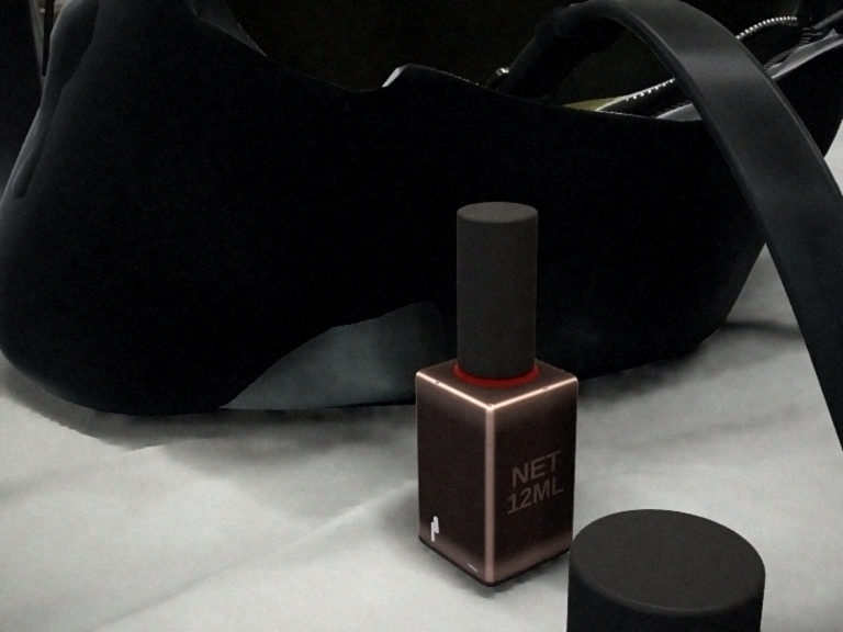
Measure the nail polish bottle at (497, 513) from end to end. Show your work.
Actual size ≈ 4.5 cm
Edges: (497, 381), (497, 585)
Size in the image = 585 - 381 = 204 px
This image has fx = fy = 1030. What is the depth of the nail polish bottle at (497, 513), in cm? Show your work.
Depth = focal length × actual size / size in the image = 1030 × 4.5 / 204 = 22.7 cm
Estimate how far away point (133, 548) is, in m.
0.251
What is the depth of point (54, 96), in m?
0.296
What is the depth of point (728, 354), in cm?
35.1
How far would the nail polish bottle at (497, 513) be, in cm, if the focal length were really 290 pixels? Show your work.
Depth = focal length × actual size / size in the image = 290 × 4.5 / 204 = 6.4 cm
